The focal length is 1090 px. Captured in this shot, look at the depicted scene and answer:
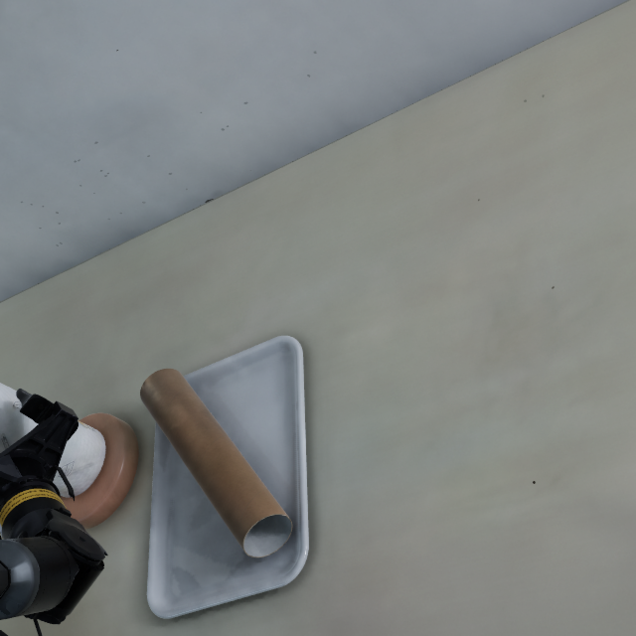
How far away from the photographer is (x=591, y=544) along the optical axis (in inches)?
32.39

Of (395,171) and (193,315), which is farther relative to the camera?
(193,315)

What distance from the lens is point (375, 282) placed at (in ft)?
3.540

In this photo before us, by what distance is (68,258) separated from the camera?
1403mm

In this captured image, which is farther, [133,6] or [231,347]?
[231,347]

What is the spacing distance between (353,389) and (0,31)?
0.495 metres

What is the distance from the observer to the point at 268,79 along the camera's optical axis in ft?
3.712

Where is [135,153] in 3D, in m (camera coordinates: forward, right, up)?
(1.229, -0.206, 0.186)

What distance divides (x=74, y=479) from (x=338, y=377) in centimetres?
31.5

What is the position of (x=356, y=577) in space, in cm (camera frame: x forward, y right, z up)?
(93.8, 3.3, -22.4)

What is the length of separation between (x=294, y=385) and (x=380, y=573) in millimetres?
225

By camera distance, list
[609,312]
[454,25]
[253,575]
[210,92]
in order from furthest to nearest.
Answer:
1. [210,92]
2. [454,25]
3. [253,575]
4. [609,312]

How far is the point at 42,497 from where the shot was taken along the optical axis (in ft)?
3.036

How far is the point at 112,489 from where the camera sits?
3.766ft

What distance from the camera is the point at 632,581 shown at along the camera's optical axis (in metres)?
0.791

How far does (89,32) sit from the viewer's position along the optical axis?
1.076 meters
